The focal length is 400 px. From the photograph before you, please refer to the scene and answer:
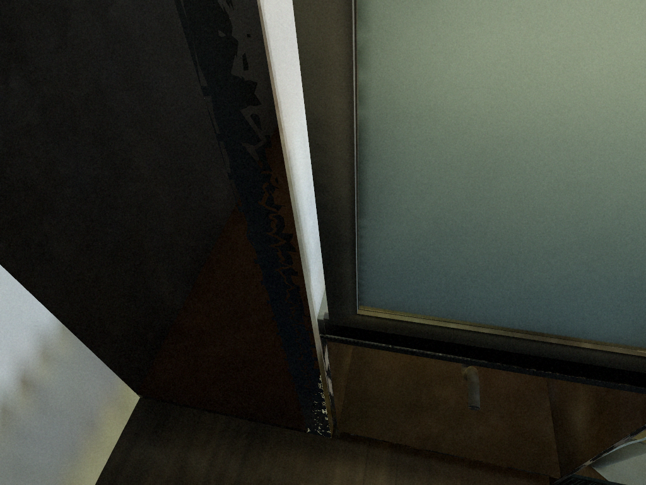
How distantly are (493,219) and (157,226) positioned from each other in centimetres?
160.8

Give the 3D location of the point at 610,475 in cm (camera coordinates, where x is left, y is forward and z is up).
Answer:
(-111.3, 155.7, -89.8)

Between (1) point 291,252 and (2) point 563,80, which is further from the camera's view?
(1) point 291,252

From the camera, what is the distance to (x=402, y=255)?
0.760 metres

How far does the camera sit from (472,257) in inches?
28.46

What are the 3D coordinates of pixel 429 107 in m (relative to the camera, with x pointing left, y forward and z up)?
(-0.140, 0.531, 0.177)

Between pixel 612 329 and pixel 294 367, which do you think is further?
pixel 294 367

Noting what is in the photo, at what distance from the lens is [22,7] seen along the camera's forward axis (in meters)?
1.134

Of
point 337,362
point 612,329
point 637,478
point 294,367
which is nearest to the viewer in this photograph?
point 612,329

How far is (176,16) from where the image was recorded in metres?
1.832

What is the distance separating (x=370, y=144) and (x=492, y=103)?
169mm

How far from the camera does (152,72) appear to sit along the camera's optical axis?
1.714m

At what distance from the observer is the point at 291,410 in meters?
1.767

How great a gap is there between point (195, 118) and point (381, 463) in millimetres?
1837

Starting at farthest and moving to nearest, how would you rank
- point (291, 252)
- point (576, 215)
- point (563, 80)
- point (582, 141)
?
point (291, 252) → point (576, 215) → point (582, 141) → point (563, 80)

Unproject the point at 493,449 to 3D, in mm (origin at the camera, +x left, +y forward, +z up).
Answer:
(-651, 1538, -791)

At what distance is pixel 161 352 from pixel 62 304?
0.697m

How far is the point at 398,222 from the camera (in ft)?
2.293

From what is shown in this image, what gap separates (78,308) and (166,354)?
622 millimetres

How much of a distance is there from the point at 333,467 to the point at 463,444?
524mm

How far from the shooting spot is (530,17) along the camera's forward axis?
0.431 m

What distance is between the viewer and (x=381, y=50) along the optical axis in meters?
0.490

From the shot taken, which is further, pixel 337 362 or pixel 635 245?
pixel 337 362
